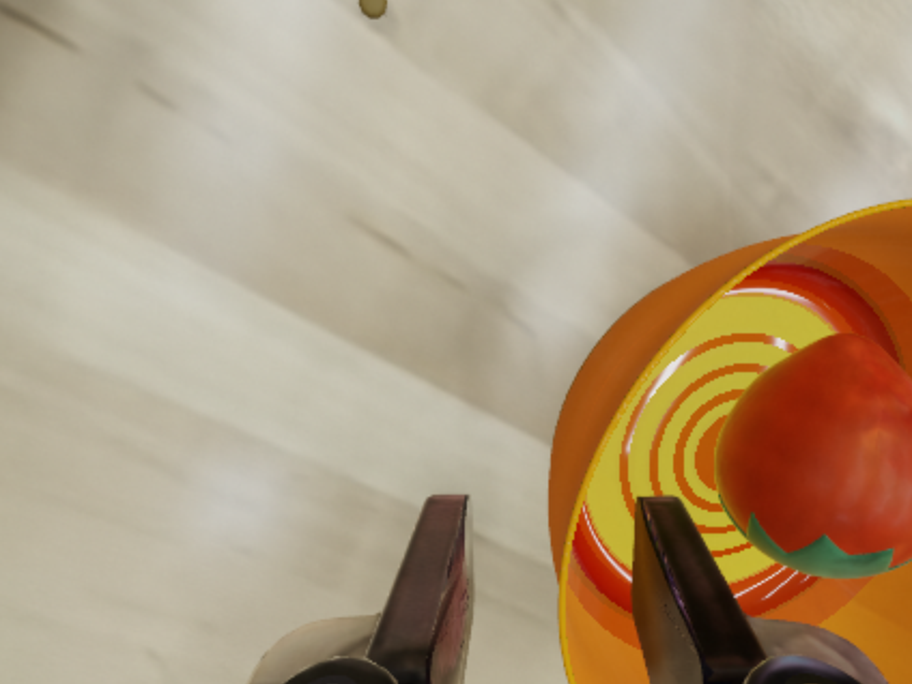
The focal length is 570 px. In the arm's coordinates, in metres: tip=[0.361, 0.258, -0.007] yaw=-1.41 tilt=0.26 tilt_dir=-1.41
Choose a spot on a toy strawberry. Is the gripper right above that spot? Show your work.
Toy strawberry: pixel (829, 493)
Spot straight below the gripper: (502, 451)
Offset right in the image ≈ 0.050 m
Offset up in the image ≈ 0.004 m
Image right, in the arm's axes = (cos(yaw), sin(yaw)) = (cos(-1.41), sin(-1.41)) = (0.160, -0.987)
Image up, in the arm's axes = (-sin(yaw), cos(yaw)) = (0.987, 0.160)
Move = offset right × image right + offset up × image up = 0.050 × (0.160, -0.987) + 0.004 × (0.987, 0.160) = (0.012, -0.049) m
Goal = tip + move = (0.361, 0.258) + (0.012, -0.049) = (0.373, 0.209) m
Length of the move = √(0.012² + (-0.049)²) = 0.050 m
Lined up (within 0.02 m)? 0.050 ≥ 0.02, so no
